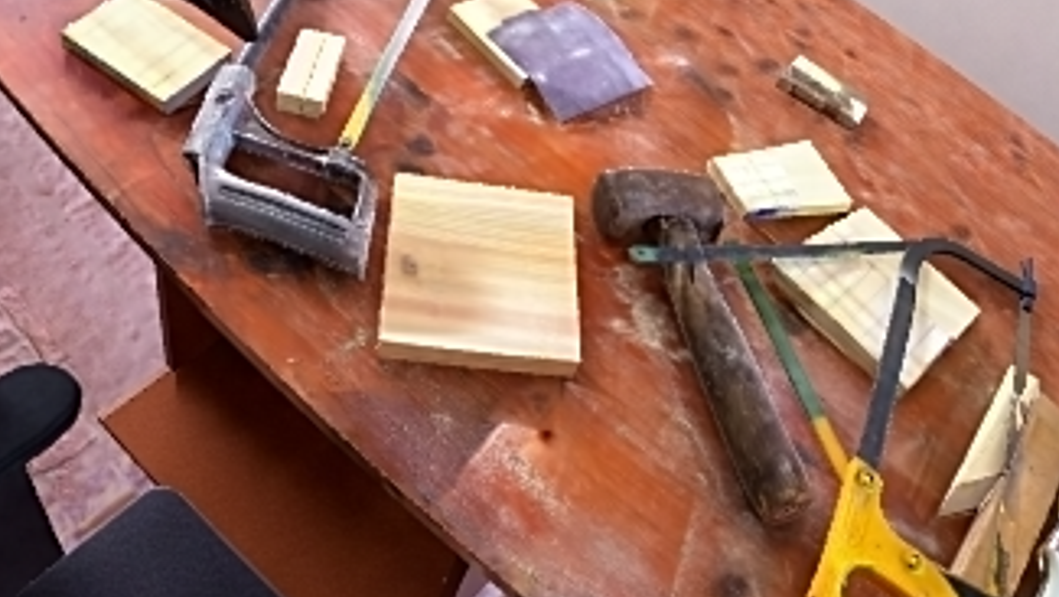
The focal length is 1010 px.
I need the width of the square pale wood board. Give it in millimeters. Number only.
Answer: 122
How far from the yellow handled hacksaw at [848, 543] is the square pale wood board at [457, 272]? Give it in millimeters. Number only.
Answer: 285
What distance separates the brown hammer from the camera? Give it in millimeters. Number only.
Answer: 673
